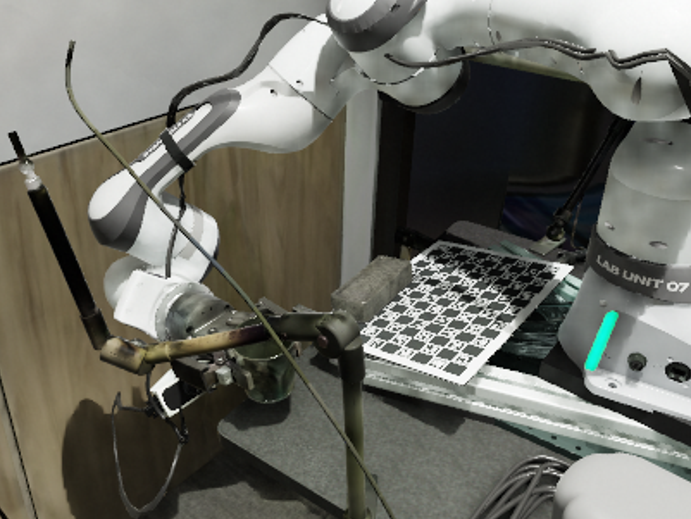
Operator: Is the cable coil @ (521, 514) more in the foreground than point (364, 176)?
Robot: Yes.
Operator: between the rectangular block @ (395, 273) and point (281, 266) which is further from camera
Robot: Point (281, 266).
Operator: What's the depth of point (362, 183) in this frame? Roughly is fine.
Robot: Roughly 180 cm.
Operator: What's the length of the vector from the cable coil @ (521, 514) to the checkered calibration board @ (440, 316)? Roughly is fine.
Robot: Roughly 25 cm.
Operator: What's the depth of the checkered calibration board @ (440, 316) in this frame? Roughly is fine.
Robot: Roughly 83 cm.
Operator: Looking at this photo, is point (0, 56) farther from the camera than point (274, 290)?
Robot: No.
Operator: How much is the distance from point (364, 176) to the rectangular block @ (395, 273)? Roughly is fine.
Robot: Roughly 95 cm.
